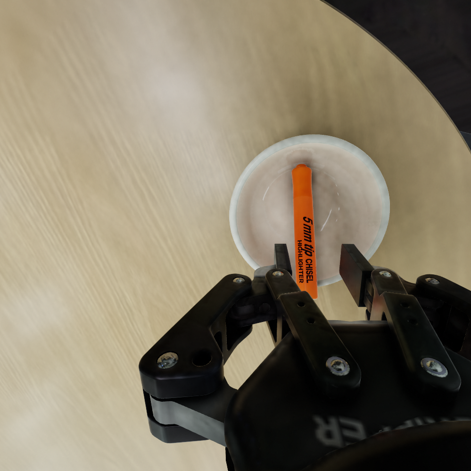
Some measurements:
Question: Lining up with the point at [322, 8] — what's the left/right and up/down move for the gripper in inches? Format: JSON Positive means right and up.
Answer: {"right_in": 0.7, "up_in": 7.0}

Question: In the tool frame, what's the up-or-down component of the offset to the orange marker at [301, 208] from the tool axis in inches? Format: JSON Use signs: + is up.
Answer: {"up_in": 0.6}

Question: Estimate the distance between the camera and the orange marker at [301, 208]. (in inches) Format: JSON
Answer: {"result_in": 9.0}

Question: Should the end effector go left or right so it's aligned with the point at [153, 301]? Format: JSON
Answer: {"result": "left"}

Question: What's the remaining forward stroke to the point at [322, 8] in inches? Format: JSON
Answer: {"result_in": 4.4}

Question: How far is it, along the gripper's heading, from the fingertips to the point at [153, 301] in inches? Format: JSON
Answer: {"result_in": 4.5}

